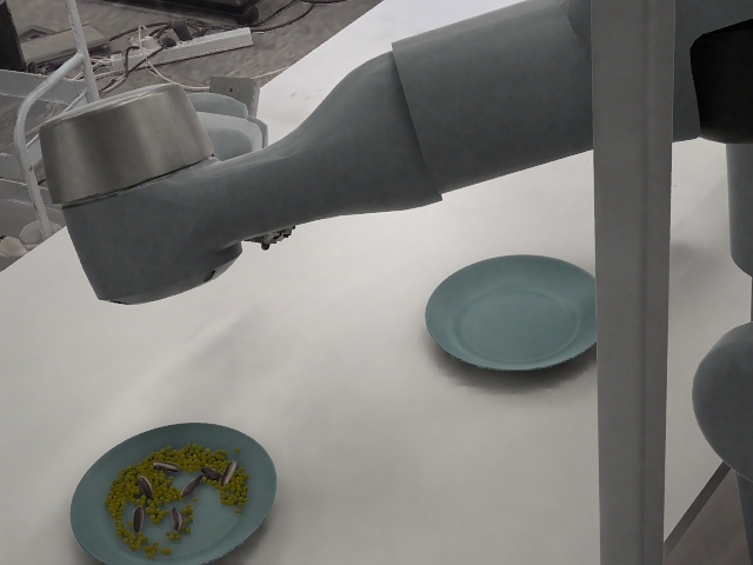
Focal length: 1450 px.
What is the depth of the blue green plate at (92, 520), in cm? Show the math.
Real span ≈ 18.2 cm
Edges: (74, 493), (275, 493)
Span in the image = 275 − 74 = 201 px
Depth = focal length × real span / span in the image = 1450 × 18.2 / 201 = 131.3 cm
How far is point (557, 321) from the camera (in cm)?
143.5
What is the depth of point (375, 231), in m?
1.602
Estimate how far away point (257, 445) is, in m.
1.312
